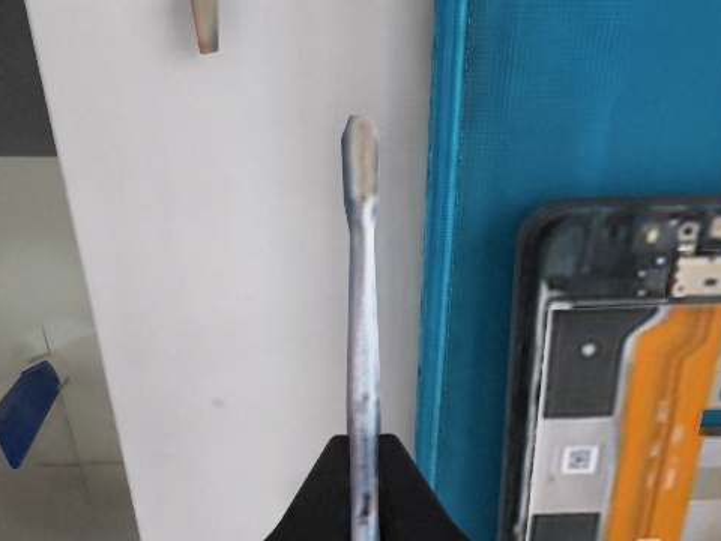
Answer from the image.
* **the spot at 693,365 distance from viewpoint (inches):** 5
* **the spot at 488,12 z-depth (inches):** 4
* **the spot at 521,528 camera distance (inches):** 6
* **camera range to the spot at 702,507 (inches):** 6
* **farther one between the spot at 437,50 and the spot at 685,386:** spot at 685,386
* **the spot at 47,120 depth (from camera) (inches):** 26
